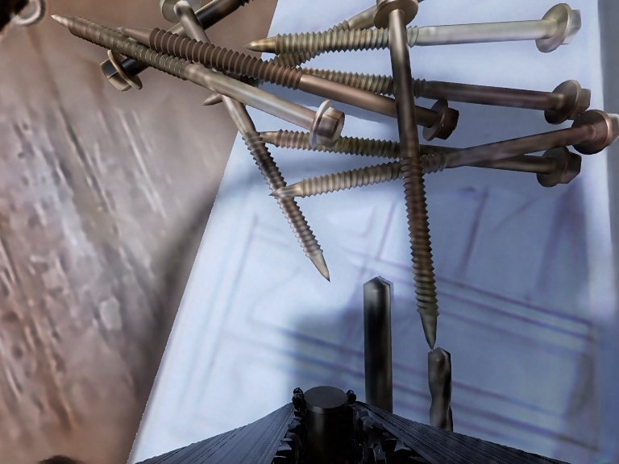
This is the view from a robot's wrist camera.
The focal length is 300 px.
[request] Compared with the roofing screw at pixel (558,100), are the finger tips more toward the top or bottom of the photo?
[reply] Bottom.
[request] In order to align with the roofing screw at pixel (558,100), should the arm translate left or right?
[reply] right
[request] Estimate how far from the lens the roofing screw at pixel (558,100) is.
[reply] About 91 millimetres.
